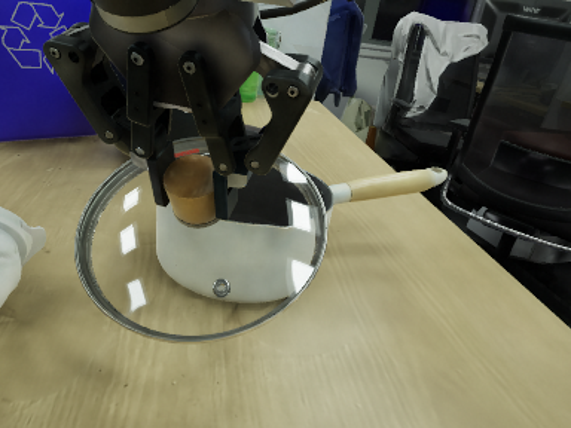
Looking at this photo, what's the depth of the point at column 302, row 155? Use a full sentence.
The distance from the camera to the point at column 302, row 155 is 30.4 inches.

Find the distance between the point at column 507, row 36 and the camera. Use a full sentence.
From the lens, the point at column 507, row 36 is about 56.3 inches away.

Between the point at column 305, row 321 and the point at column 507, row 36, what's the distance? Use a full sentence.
Measured point to point, the point at column 305, row 321 and the point at column 507, row 36 are 56.2 inches apart.

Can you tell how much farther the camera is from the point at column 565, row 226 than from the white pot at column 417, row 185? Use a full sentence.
The distance from the camera to the point at column 565, row 226 exceeds that to the white pot at column 417, row 185 by 44.0 inches.

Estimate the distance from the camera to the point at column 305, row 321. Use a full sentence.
The point at column 305, row 321 is at a depth of 14.5 inches.

